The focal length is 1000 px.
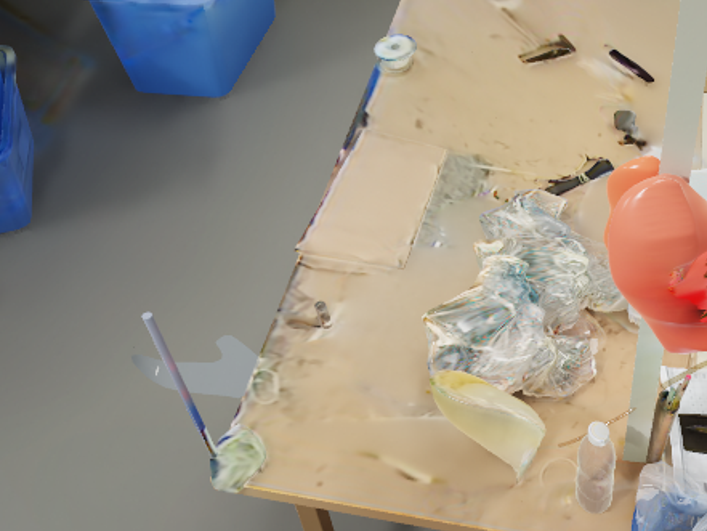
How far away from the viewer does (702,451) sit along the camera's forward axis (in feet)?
5.443

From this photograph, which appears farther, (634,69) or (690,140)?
(634,69)

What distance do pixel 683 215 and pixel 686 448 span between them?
67.8cm

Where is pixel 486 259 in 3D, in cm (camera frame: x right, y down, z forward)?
(24.3, -1.1, 181.3)

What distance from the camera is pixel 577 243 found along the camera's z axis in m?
1.920

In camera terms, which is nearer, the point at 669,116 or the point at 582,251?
the point at 669,116

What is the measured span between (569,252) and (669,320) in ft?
2.102

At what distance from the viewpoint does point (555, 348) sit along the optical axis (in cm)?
178.5

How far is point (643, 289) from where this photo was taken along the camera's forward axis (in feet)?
3.889

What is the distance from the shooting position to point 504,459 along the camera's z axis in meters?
1.719

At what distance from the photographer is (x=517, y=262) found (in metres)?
1.805

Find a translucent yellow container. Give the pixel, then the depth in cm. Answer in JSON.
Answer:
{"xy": [486, 413], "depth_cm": 159.3}

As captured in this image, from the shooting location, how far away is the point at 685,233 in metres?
1.131

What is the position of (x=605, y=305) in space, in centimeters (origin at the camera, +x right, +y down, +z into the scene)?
(48.4, 7.7, 189.2)

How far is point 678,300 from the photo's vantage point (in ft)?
3.922

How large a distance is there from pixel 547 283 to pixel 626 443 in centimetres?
34.5

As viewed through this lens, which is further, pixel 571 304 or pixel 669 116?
pixel 571 304

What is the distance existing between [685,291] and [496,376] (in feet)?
2.124
